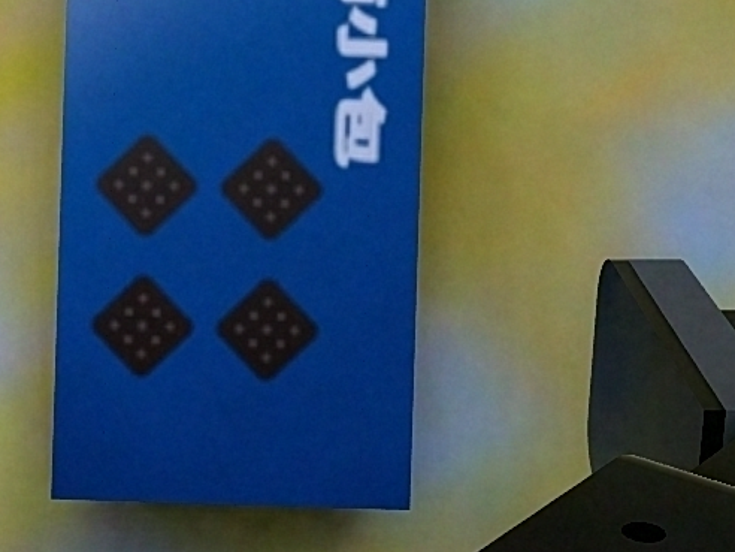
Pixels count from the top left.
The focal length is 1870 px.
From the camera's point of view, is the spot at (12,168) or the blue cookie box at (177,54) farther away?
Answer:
The spot at (12,168).
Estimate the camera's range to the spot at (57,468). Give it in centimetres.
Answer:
Around 24 centimetres.
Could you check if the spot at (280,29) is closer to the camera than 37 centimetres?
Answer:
Yep.
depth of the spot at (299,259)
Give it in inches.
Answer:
Around 9 inches.
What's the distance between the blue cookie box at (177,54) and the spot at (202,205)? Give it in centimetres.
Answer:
Around 2 centimetres.
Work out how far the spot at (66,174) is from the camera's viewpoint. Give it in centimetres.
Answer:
Around 24 centimetres.
